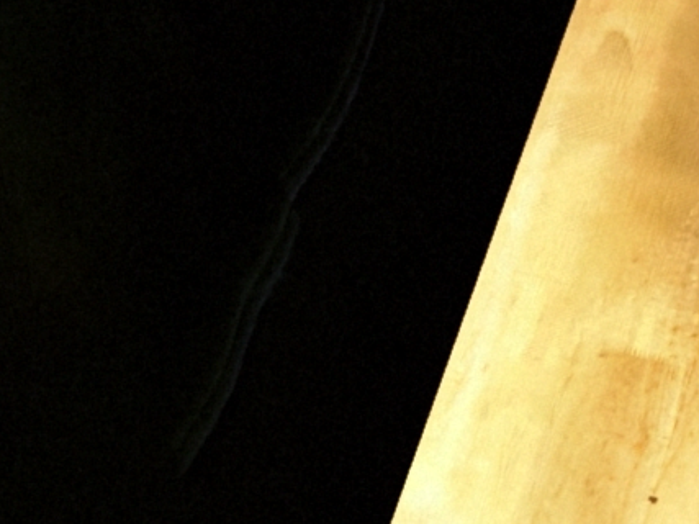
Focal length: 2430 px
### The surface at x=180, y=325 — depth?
169 cm

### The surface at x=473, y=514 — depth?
153 cm

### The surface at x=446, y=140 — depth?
216 cm

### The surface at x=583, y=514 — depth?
151 cm

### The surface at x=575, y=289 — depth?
158 cm

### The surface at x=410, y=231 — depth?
209 cm

